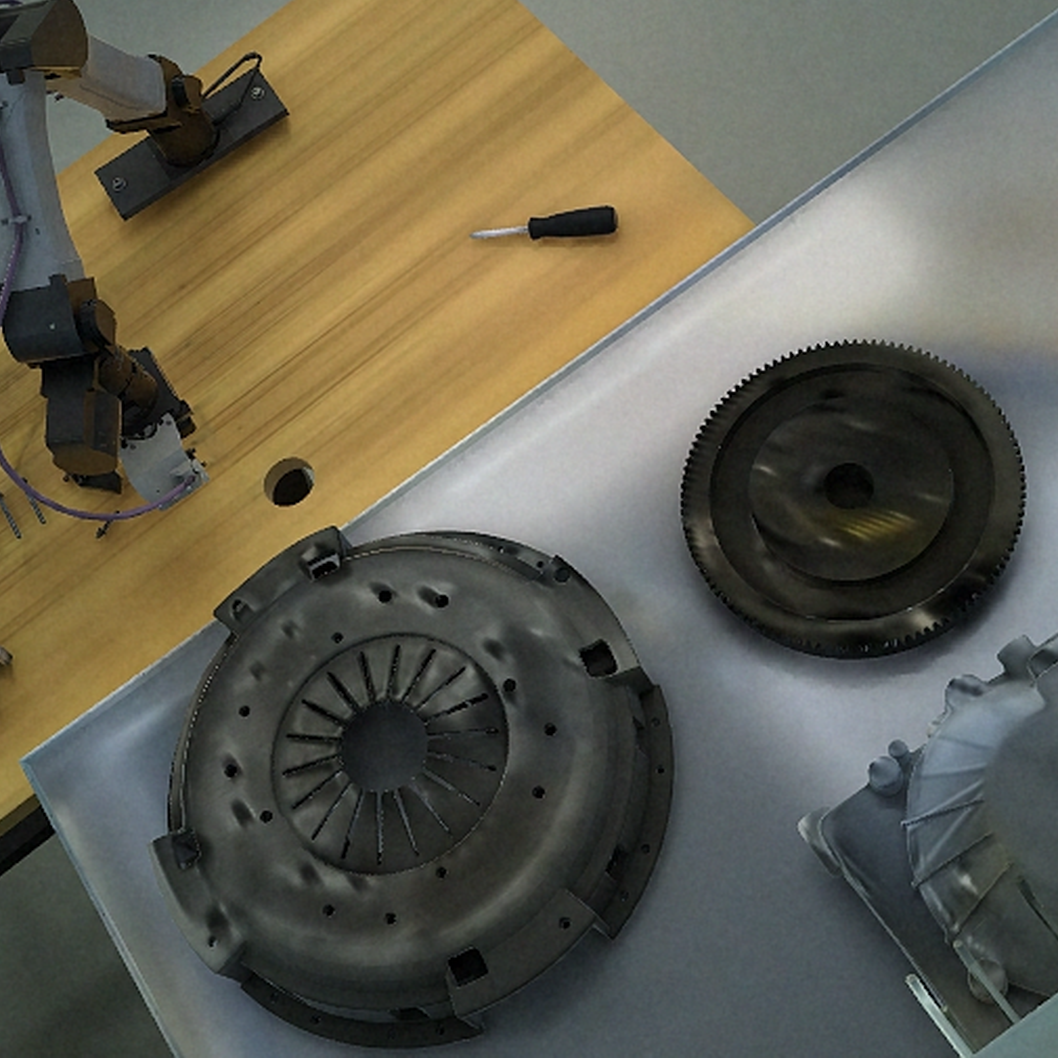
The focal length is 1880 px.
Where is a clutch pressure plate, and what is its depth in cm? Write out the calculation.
Position in the image: (388, 912)
Endpoints: (349, 1045), (491, 536)
Span in the image = √((491 - 349)² + (1045 - 536)²) = 528 px
Physical span ≈ 42.7 cm
Distance = focal length × physical span / span in the image = 1880 × 42.7 / 528 = 152.0 cm
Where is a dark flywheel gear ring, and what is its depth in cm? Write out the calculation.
Position in the image: (912, 524)
Endpoints: (682, 499), (1021, 499)
Span in the image = 1021 - 682 = 339 px
Physical span ≈ 27.6 cm
Distance = focal length × physical span / span in the image = 1880 × 27.6 / 339 = 153.1 cm
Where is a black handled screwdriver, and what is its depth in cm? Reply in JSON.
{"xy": [600, 221], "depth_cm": 182.7}
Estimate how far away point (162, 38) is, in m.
3.119
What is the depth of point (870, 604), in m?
1.514
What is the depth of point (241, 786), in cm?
153.0
